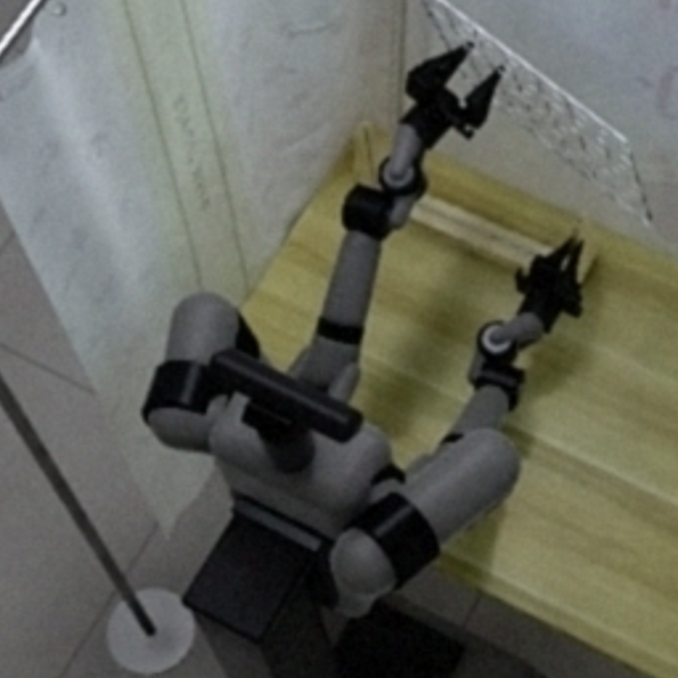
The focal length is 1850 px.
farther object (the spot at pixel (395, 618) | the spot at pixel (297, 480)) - The spot at pixel (395, 618)
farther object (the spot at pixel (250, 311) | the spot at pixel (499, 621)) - The spot at pixel (499, 621)
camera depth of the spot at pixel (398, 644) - 3.17 m
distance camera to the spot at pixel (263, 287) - 2.87 m
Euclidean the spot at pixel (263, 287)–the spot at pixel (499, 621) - 0.88 m
